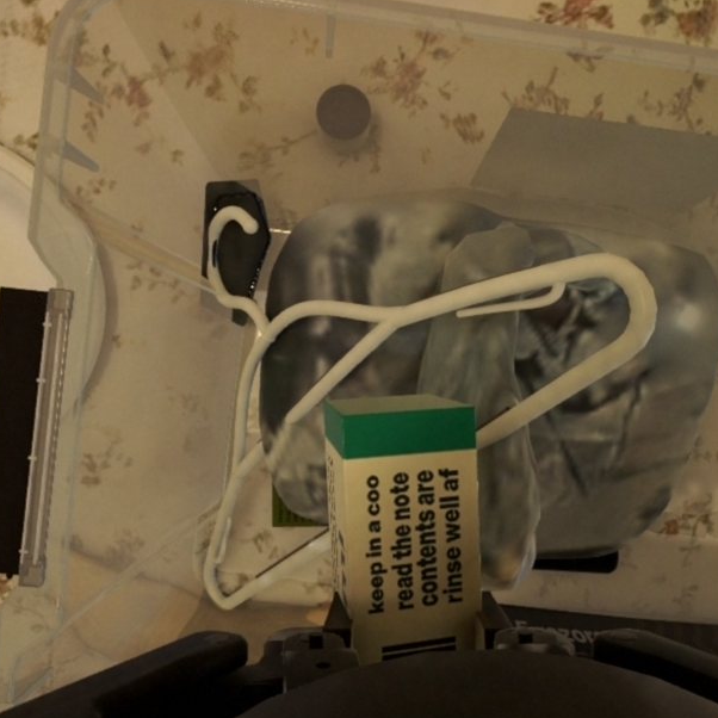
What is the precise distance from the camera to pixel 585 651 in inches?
18.35

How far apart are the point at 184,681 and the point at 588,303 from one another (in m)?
0.415

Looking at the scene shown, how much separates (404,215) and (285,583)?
312 millimetres

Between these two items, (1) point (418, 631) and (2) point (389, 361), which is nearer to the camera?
(1) point (418, 631)

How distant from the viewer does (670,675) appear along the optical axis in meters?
0.106

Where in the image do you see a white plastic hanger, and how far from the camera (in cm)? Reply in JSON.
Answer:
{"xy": [641, 290], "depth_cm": 22.4}

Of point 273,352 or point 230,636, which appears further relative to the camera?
point 273,352

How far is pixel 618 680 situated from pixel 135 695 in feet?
0.280

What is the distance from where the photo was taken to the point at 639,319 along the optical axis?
22.5cm

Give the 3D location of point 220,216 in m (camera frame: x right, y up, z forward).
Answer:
(-0.090, 0.093, 0.420)

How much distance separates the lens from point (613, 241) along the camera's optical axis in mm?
465

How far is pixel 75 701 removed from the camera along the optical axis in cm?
9.5

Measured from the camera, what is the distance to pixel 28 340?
0.902ft

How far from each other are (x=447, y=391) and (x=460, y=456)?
18.8 cm

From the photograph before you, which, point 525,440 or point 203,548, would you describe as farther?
point 203,548

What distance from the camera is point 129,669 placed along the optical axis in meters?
0.108

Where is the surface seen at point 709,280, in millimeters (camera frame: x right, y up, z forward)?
(273, 61, 484)

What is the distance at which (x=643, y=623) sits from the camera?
0.517 metres

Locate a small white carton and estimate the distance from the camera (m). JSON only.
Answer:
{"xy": [390, 463], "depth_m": 0.144}
